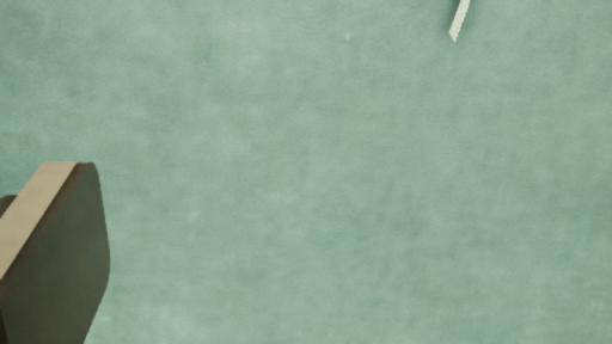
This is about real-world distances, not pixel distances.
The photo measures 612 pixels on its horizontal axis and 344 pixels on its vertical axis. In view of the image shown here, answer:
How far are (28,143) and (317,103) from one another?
180mm

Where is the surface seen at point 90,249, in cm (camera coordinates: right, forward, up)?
(-3.2, 10.5, -1.1)

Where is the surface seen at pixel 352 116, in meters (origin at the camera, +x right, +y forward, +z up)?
(0.028, 0.432, 0.034)

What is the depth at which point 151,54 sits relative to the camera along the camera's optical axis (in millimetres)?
415

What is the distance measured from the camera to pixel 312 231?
0.47 meters

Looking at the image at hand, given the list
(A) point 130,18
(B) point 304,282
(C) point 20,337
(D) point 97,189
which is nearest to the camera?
(C) point 20,337

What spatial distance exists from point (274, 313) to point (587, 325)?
22.0cm

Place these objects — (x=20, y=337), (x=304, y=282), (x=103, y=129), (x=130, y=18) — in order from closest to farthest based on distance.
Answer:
(x=20, y=337) < (x=130, y=18) < (x=103, y=129) < (x=304, y=282)

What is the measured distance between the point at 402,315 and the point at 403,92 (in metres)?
0.17

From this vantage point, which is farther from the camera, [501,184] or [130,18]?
[501,184]

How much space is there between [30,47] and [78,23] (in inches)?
1.29

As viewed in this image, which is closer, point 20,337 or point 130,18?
point 20,337

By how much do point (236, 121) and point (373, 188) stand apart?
97 mm

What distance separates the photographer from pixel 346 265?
18.97 inches

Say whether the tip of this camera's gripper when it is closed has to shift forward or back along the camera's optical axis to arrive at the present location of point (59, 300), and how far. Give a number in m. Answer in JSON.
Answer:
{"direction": "back", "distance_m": 0.026}

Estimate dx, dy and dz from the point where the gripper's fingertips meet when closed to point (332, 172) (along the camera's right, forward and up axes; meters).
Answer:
(0.006, 0.333, 0.004)

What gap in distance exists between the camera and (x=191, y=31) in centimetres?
40.9

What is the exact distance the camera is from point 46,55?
16.37 inches

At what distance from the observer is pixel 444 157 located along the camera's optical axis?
444 mm

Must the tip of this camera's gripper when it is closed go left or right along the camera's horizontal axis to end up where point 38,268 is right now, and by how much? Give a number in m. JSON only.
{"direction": "left", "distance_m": 0.043}

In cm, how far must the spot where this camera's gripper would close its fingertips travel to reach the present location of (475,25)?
31.4

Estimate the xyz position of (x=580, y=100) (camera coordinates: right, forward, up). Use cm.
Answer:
(16.4, 42.7, 4.2)

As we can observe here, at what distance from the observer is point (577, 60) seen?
0.41m

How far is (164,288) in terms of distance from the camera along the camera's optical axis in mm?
491

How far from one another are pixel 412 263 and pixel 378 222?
0.132 feet

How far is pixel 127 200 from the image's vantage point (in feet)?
1.51

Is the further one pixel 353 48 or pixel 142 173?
pixel 142 173
